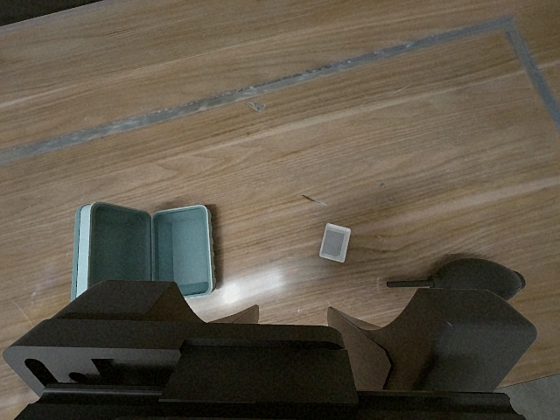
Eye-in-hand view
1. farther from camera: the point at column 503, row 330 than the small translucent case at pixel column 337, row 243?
no
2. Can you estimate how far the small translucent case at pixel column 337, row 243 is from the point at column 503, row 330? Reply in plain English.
From the point at column 503, row 330 to the small translucent case at pixel column 337, row 243 it is 22.1 cm.
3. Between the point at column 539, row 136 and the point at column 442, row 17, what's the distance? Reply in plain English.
Measured point to point, the point at column 539, row 136 and the point at column 442, row 17 are 24.0 cm apart.
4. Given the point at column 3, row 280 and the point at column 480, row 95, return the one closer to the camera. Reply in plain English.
Comparing the point at column 3, row 280 with the point at column 480, row 95, the nearer to the camera is the point at column 480, row 95.
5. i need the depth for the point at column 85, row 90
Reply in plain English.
Relative to the camera, the point at column 85, row 90 sits at a depth of 36.1 cm.
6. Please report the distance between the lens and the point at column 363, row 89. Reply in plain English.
Seen from the camera, the point at column 363, row 89 lies at a depth of 29.4 cm.
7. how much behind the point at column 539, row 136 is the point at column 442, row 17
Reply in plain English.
Depth-wise, the point at column 442, row 17 exceeds the point at column 539, row 136 by 5.1 cm.
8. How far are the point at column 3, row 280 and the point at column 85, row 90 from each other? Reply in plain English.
The point at column 85, row 90 lies at a distance from the point at column 3, row 280 of about 31.3 cm.
